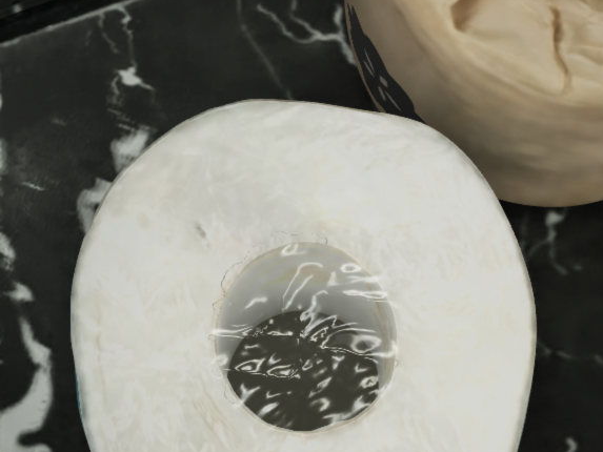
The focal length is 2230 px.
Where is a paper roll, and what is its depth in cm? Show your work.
Location: (243, 374)
Edge pixels: (70, 323), (533, 375)
Apparent span = √((533 - 70)² + (375 - 323)²) = 466 px
Physical span ≈ 10.2 cm
Depth = focal length · physical span / apparent span = 2230 · 10.2 / 466 = 48.8 cm
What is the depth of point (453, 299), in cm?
49.0
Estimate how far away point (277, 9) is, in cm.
61.1
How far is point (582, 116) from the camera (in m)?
0.50
